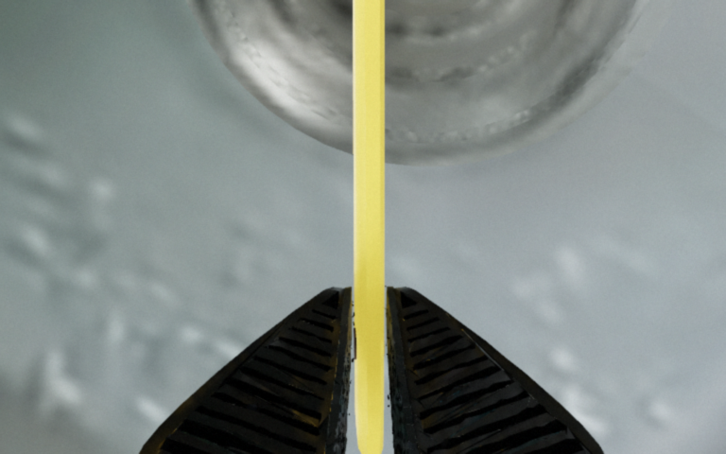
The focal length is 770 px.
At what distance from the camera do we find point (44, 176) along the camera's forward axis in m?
0.192

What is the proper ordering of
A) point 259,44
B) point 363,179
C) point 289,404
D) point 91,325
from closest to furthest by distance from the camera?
1. point 289,404
2. point 363,179
3. point 259,44
4. point 91,325

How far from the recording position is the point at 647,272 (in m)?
0.192

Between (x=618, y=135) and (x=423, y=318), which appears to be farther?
(x=618, y=135)

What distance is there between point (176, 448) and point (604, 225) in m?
0.123

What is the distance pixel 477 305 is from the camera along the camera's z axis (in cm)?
19.9

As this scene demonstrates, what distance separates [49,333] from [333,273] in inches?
3.08

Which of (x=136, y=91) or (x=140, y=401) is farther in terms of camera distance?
(x=140, y=401)

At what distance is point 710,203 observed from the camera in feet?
0.609

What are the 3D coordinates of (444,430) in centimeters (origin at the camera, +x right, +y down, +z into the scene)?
(1.1, 2.9, 10.7)

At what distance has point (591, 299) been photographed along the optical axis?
0.642 feet

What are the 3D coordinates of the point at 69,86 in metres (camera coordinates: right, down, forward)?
(-0.071, -0.034, 0.186)

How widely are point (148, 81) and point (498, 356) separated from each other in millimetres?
112

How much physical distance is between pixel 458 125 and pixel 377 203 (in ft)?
0.199

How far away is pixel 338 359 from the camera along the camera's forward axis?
119 millimetres

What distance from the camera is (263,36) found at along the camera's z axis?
0.182 metres

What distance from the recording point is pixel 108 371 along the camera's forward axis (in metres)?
0.208

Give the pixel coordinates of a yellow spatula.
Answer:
[366, 179]
